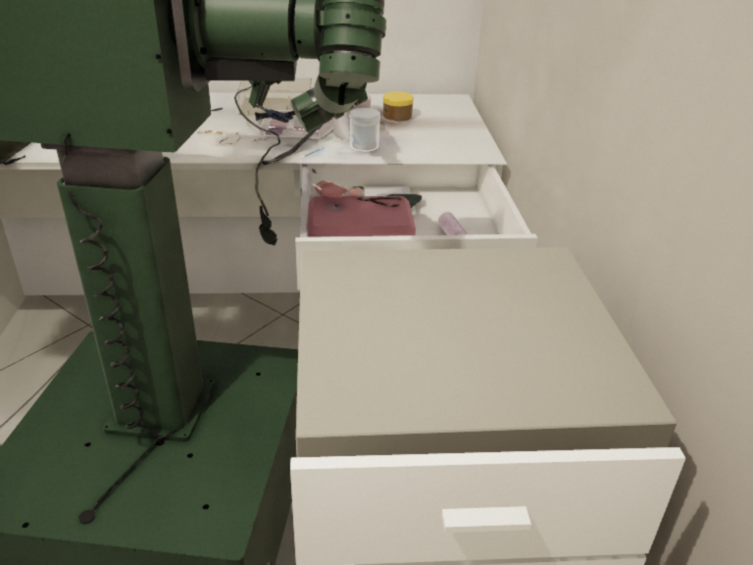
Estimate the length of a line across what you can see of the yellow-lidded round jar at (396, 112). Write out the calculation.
Actual span ≈ 7.9 cm
Edges: (383, 112), (412, 113)
Span in the image = √((412 − 383)² + (113 − 112)²) = 29 px
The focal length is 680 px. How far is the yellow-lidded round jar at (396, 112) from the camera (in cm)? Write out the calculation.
Depth = focal length × actual span / span in the image = 680 × 7.9 / 29 = 185.2 cm
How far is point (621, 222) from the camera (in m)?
1.09
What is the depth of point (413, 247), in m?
1.31
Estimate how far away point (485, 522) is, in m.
0.79
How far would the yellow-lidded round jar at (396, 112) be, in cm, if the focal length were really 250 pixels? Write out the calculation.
Depth = focal length × actual span / span in the image = 250 × 7.9 / 29 = 68.1 cm
